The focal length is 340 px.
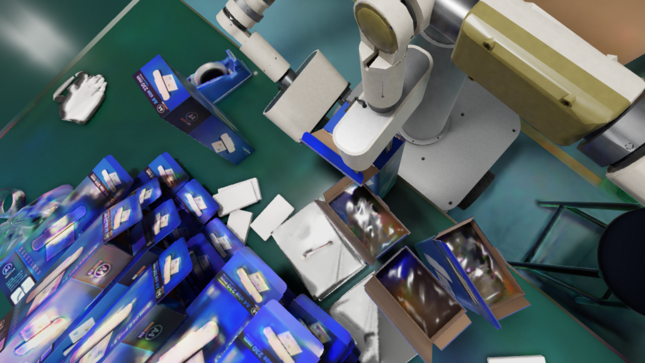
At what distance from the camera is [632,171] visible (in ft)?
0.659

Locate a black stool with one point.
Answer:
(624,236)

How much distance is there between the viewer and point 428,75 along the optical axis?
39.4cm

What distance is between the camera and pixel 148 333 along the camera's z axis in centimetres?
61.4

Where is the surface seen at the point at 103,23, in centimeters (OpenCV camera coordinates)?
(-78.5, -56.8, 121.2)

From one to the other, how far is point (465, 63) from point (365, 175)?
0.294 m

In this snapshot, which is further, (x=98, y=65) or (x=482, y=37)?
(x=98, y=65)

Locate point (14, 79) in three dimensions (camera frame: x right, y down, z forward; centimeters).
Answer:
(-111.7, -36.9, 122.5)

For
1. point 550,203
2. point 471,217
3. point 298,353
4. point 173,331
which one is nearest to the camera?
point 471,217

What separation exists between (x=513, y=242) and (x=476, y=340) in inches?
31.65

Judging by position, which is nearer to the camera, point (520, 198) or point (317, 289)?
point (317, 289)

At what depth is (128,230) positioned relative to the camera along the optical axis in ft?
2.613

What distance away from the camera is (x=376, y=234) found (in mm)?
550

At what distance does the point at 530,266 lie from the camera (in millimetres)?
1207

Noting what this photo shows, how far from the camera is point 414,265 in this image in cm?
53.4

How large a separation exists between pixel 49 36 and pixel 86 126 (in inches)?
16.88

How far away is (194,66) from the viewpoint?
110.5cm

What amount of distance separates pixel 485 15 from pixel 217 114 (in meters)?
0.700

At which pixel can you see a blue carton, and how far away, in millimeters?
(189, 106), 677 millimeters
